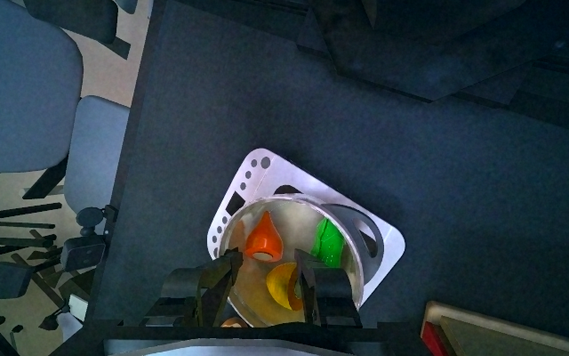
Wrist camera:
Q: What's the grasp width for the orange food @ 256,248? [cm]
A: 3.0
Q: The orange food @ 256,248 is how far from the camera? [cm]
A: 18.4
Q: How long is it, the orange food @ 256,248? [cm]
A: 4.7
